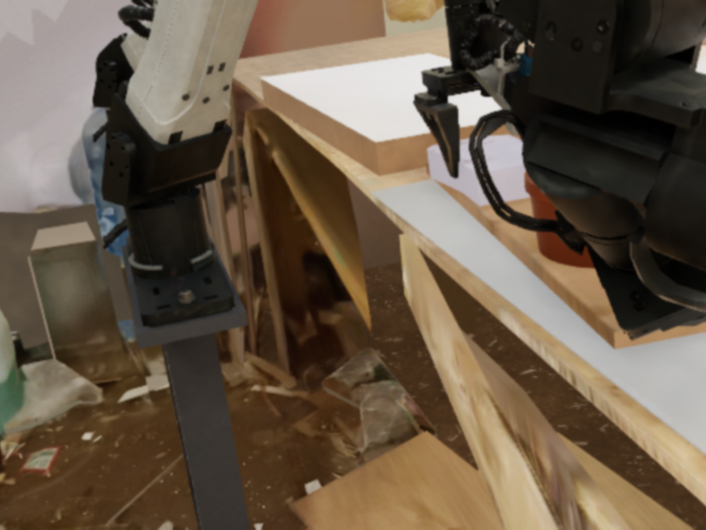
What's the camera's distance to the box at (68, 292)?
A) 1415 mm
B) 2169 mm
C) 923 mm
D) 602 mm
B)
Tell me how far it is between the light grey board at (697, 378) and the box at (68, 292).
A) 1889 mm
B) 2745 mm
A)
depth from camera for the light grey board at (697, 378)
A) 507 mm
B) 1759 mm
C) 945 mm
A)
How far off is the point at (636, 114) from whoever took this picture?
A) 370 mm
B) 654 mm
A)
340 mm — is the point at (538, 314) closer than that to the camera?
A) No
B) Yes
A)
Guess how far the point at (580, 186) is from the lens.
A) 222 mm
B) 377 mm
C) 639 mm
B)
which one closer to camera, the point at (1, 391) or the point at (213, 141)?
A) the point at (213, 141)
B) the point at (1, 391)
A)
